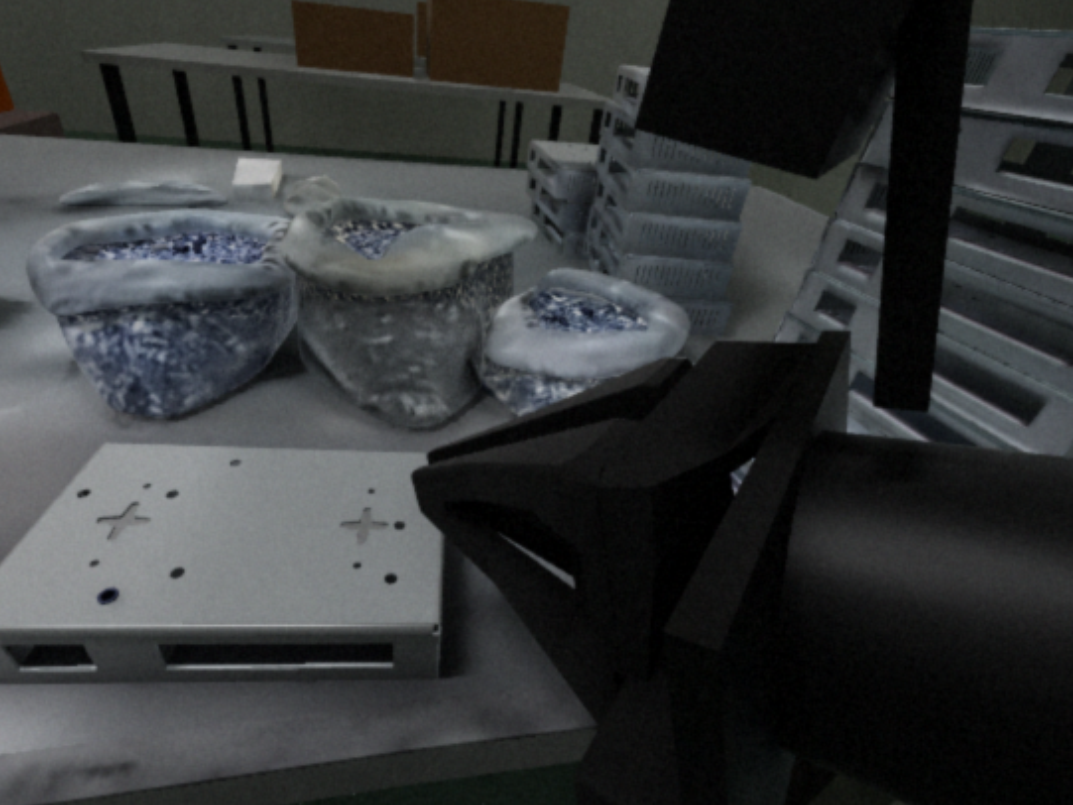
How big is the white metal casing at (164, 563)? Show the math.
True size ≈ 13.6 cm
Opposite edges: (1, 563), (444, 563)
Size in the image = 444 - 1 = 443 px
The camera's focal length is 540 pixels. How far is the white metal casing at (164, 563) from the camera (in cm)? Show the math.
Distance from the camera = focal length · true size / size in the image = 540 · 13.6 / 443 = 16.6 cm
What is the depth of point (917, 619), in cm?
7.0
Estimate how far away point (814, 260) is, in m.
0.298
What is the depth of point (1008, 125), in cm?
21.3
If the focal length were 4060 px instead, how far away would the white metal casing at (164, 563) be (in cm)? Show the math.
Distance from the camera = focal length · true size / size in the image = 4060 · 13.6 / 443 = 124.6 cm
